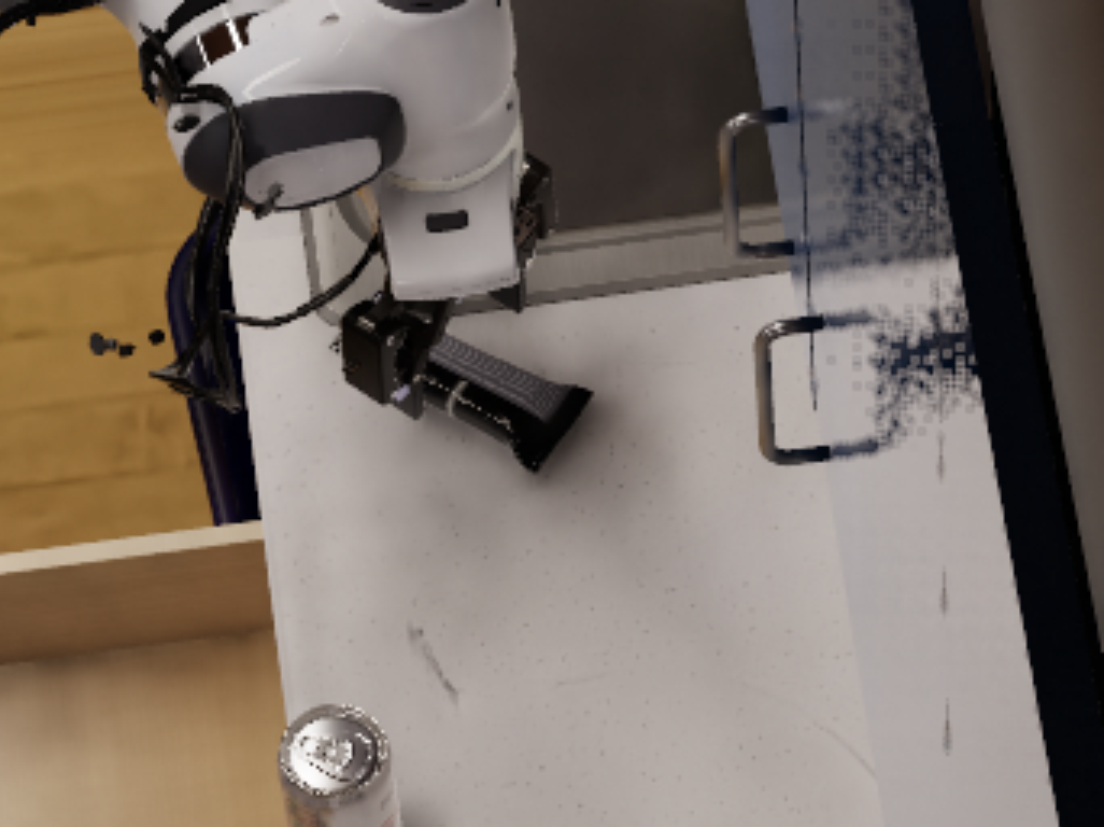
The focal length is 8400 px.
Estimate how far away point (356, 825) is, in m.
4.218
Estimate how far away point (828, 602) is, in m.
4.350
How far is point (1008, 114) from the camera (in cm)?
276.6
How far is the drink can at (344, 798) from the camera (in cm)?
423.7
